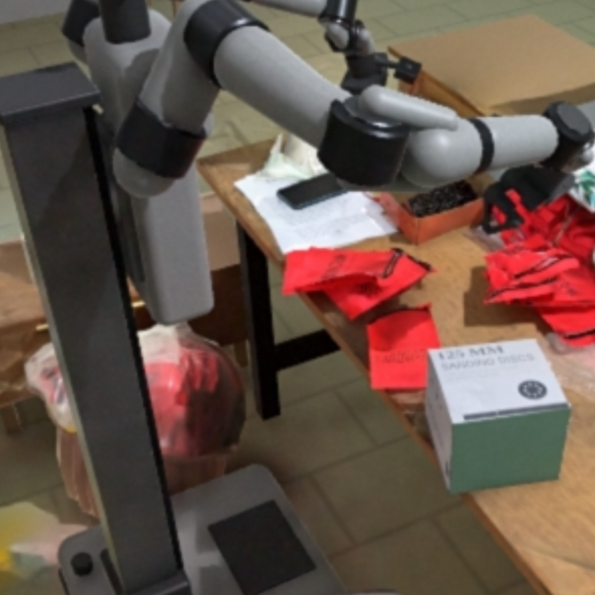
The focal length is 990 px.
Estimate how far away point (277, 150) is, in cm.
203.5
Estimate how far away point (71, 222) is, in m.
1.310
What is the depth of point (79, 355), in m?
1.434
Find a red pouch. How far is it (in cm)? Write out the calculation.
Pixel: (412, 327)
Edges: (369, 349), (439, 343)
Size in the image = √((439 − 369)² + (349 − 343)²) = 70 px
True size ≈ 11.2 cm
Distance from the camera = focal length × true size / size in the image = 990 × 11.2 / 70 = 158.4 cm
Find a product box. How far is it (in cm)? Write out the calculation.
Pixel: (511, 388)
Edges: (490, 343), (506, 485)
Size in the image = √((506 − 490)² + (485 − 343)²) = 143 px
True size ≈ 19.9 cm
Distance from the camera = focal length × true size / size in the image = 990 × 19.9 / 143 = 137.8 cm
